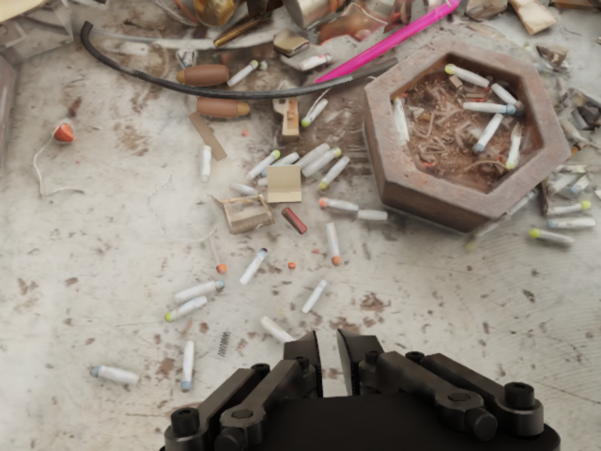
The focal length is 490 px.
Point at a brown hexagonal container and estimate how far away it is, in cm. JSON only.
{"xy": [424, 165], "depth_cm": 28.4}
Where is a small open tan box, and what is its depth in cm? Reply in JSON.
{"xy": [255, 209], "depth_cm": 31.0}
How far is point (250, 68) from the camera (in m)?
0.342
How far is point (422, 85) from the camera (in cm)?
30.1
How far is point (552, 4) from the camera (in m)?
0.356
